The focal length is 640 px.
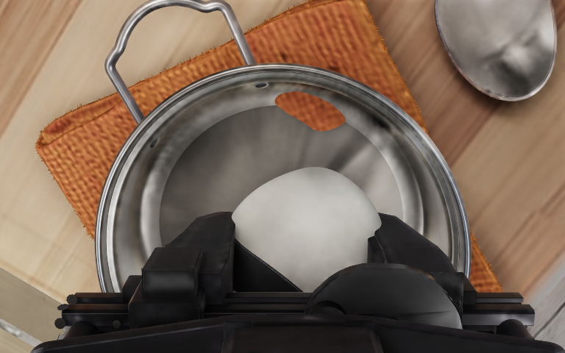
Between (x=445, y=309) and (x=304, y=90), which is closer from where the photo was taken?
(x=445, y=309)

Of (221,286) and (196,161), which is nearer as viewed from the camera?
(221,286)

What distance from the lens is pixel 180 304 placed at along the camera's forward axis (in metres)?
0.129

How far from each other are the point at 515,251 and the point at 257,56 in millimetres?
106

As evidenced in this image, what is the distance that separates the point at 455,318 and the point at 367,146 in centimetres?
7.6

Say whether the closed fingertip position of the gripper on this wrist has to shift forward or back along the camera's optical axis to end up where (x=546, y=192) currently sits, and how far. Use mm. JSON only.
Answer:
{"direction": "forward", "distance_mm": 23}

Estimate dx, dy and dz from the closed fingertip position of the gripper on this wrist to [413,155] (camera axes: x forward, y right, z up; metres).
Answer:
(0.005, 0.036, 0.027)

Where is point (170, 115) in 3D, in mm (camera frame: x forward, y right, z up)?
(161, -28, 16)

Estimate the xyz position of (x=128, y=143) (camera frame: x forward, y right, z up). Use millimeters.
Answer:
(158, -38, 8)

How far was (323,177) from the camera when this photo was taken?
0.539ft

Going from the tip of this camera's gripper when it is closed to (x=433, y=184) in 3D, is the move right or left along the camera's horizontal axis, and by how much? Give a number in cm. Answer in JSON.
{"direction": "right", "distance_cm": 3.8}

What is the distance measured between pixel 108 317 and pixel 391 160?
96 millimetres

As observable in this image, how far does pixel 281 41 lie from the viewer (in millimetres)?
179

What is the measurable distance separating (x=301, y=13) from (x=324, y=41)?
0.033ft

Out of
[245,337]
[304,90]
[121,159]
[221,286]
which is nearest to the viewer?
[245,337]

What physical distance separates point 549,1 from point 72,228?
160 millimetres

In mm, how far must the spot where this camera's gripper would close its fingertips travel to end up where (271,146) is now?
31

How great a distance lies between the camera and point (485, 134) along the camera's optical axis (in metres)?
0.199

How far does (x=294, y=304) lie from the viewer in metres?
0.137

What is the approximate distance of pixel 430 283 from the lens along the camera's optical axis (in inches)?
4.82

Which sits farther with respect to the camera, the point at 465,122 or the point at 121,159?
the point at 465,122

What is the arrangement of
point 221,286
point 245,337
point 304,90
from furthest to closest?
1. point 304,90
2. point 221,286
3. point 245,337

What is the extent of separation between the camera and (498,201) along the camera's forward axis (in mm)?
205

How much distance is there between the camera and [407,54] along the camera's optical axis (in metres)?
0.192

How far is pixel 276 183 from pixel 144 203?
0.048 m

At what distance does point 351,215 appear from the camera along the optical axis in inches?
6.16

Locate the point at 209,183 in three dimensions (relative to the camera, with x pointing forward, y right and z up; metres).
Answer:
(0.192, -0.022, -0.002)
